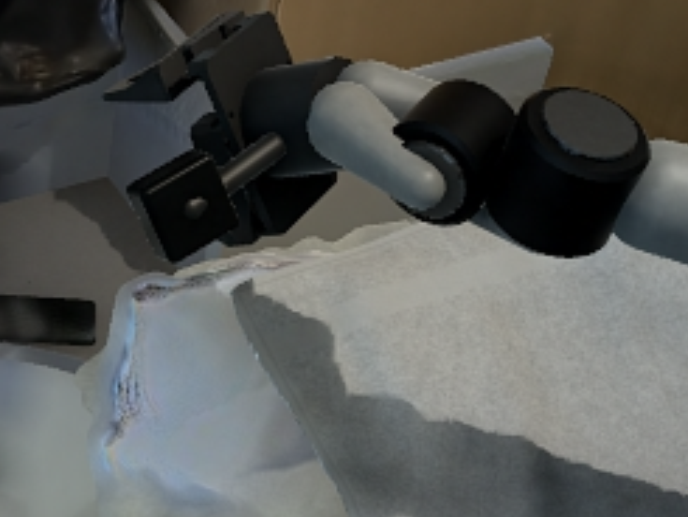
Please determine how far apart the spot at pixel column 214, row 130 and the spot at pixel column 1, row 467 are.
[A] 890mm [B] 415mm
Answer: [B]
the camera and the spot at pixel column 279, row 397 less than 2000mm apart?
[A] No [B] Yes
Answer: [B]
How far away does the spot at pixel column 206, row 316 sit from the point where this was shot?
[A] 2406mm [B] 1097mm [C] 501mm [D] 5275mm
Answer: [B]
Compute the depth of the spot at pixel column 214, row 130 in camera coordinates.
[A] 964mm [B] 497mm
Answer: [A]
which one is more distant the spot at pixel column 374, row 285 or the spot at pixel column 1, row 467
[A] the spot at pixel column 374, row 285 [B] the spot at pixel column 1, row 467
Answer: [B]
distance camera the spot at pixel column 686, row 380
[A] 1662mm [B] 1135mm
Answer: [B]
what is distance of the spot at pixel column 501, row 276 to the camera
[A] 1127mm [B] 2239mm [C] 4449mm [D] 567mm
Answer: [A]
